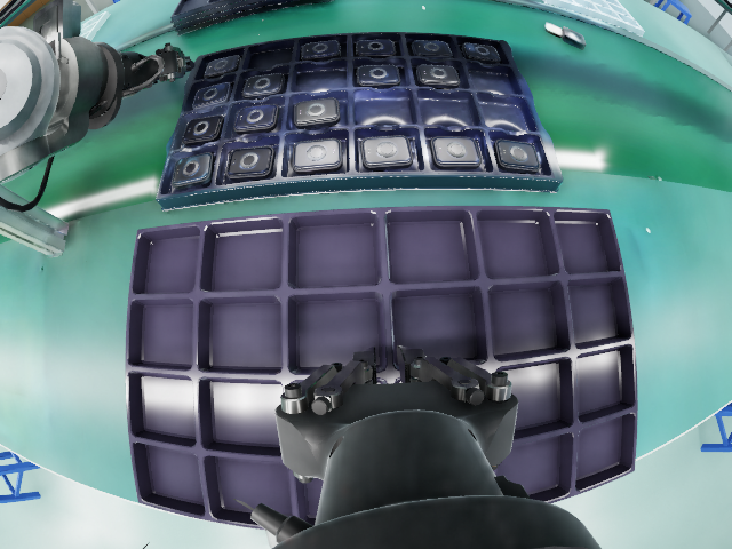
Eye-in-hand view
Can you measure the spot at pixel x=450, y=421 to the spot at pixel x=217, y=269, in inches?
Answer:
Looks like 8.9 inches.
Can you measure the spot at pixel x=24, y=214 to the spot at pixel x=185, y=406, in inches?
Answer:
Looks like 13.0 inches.
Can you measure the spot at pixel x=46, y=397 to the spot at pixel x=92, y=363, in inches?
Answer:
Looks like 4.9 inches.
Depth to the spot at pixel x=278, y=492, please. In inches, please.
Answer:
Approximately 8.1 inches.
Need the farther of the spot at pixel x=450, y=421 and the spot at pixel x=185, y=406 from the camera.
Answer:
The farther one is the spot at pixel x=185, y=406.
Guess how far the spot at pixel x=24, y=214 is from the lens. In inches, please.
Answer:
The depth is 9.5 inches.
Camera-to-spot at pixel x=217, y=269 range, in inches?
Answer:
Depth: 9.9 inches.
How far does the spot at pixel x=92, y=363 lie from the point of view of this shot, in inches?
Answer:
The spot at pixel x=92, y=363 sits about 10.9 inches away.
